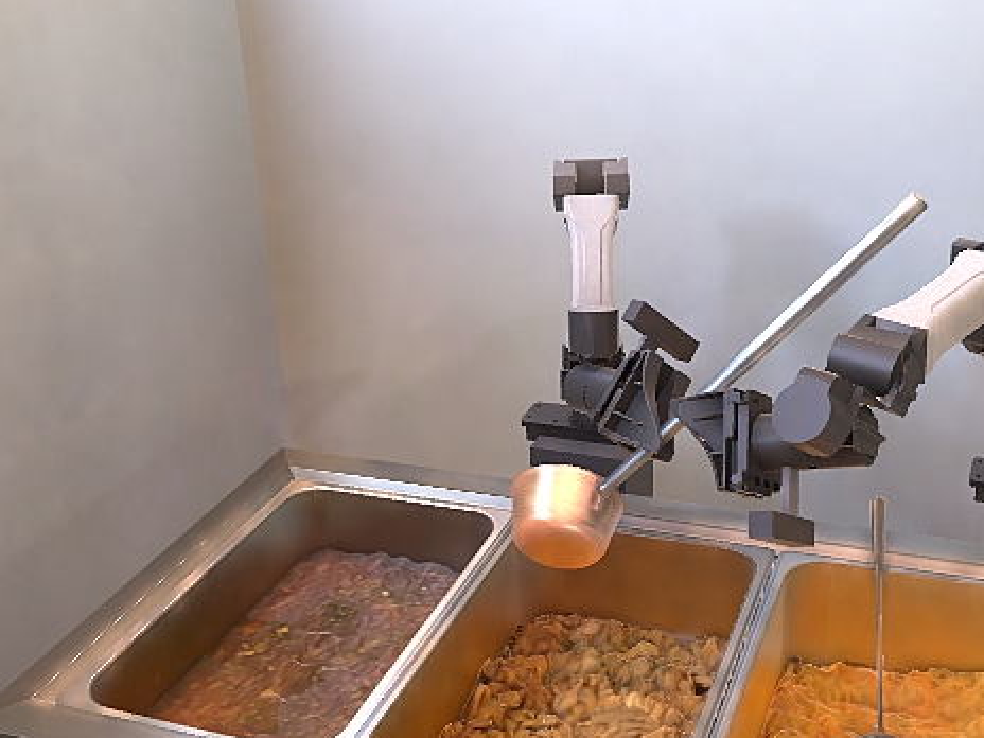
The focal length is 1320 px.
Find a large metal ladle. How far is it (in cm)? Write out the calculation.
Pixel: (584, 526)
Edge pixels: (577, 467), (594, 561)
Size in the image = √((594 - 577)² + (561 - 467)²) = 96 px
Real size ≈ 10.4 cm
Depth = focal length × real size / size in the image = 1320 × 10.4 / 96 = 143.0 cm
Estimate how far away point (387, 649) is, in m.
1.60
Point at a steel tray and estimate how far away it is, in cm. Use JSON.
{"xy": [287, 514], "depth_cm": 176.4}
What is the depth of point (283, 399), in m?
2.39
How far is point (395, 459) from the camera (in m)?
2.37
